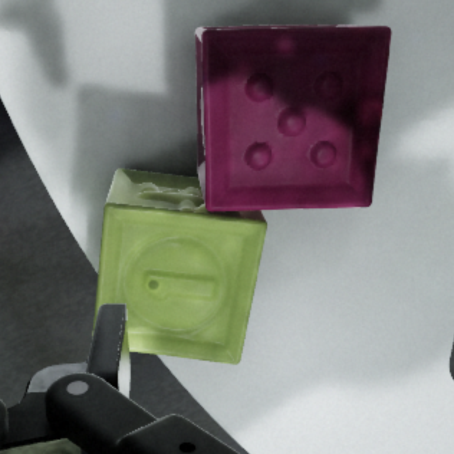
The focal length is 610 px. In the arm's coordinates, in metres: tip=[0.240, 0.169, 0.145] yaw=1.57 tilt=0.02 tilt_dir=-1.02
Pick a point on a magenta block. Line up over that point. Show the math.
Magenta block: pixel (253, 89)
Where the gripper would land: (245, 219)
Offset right in the picture ≈ -0.007 m
Offset up in the picture ≈ 0.057 m
Picture right, in the arm's axes = (cos(yaw), sin(yaw)) = (cos(1.57), sin(1.57)) = (0.001, 1.000)
Picture up, in the arm's axes = (-sin(yaw), cos(yaw)) = (-1.000, 0.001)
Move = offset right · picture right + offset up · picture up = -0.007 · (0.001, 1.000) + 0.057 · (-1.000, 0.001) = (-0.057, -0.007) m
New position = tip + move = (0.240, 0.169) + (-0.057, -0.007) = (0.183, 0.162) m
Distance to move = √((-0.057)² + (-0.007)²) = 0.057 m
Lined up before moving (within 0.02 m)? 0.057 ≥ 0.02, so no
